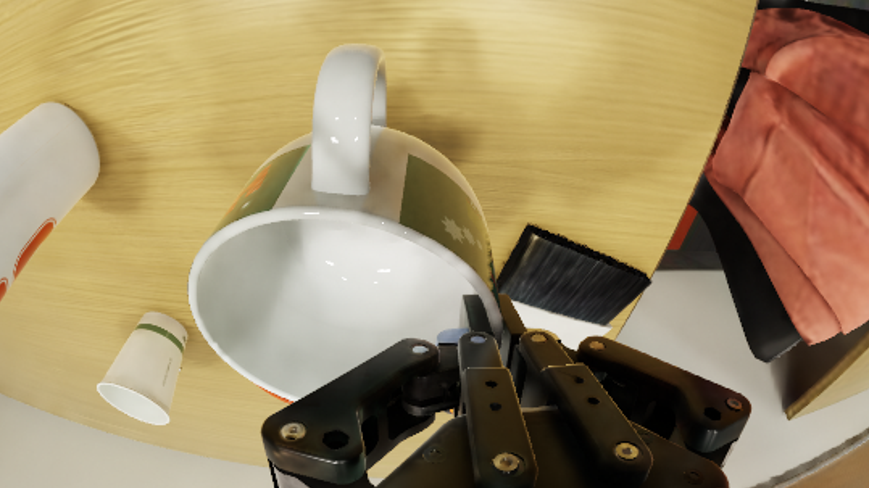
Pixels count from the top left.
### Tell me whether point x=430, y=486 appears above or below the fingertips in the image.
Below.

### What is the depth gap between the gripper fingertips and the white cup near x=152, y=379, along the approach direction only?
About 14.1 centimeters.

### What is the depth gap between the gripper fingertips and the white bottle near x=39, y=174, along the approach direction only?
About 5.5 centimeters.

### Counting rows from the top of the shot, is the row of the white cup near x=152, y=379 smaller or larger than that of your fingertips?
Larger.

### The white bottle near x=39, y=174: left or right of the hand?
Left.

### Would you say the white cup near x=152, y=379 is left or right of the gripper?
Left.

